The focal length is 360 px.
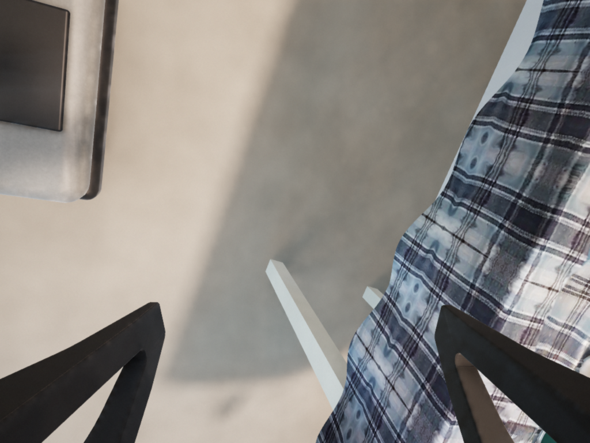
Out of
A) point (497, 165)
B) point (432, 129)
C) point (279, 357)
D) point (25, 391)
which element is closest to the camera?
point (25, 391)

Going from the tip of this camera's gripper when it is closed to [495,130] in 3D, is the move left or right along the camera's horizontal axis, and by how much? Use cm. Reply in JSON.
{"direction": "right", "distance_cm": 18.9}

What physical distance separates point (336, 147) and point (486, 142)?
2.192 ft

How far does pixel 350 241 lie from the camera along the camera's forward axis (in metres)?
1.09

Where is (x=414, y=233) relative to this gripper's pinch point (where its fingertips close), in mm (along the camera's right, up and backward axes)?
(132, 18, -284)

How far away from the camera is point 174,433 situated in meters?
1.11

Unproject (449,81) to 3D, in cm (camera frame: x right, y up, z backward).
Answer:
(44.6, 40.6, -103.8)

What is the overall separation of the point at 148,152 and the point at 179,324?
48.1 centimetres

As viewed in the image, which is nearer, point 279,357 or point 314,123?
point 314,123

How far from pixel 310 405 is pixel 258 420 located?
182 millimetres

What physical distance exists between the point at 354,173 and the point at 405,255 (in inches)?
25.83

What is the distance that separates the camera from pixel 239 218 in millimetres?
980

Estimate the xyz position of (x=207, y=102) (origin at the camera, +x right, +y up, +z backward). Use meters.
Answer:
(-0.215, 0.292, -0.879)

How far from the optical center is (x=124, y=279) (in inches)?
36.98

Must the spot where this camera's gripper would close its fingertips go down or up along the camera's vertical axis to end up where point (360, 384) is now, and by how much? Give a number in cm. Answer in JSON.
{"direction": "down", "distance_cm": 16.0}

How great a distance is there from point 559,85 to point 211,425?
123.0 centimetres

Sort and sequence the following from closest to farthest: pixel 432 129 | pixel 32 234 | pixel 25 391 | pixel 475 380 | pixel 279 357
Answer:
1. pixel 25 391
2. pixel 475 380
3. pixel 32 234
4. pixel 432 129
5. pixel 279 357

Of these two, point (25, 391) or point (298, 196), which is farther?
point (298, 196)

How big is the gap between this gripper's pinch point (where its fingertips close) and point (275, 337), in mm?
1050

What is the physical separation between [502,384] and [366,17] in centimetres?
102.5

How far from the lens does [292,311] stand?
790 millimetres

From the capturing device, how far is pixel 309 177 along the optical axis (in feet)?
3.29

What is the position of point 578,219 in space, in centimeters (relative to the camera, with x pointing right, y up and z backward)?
(22.7, 0.2, -28.7)

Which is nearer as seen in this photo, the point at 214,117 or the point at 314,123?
the point at 214,117

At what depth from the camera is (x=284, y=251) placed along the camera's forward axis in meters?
1.04

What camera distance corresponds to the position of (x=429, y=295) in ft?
1.21

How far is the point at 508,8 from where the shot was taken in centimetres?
102.7
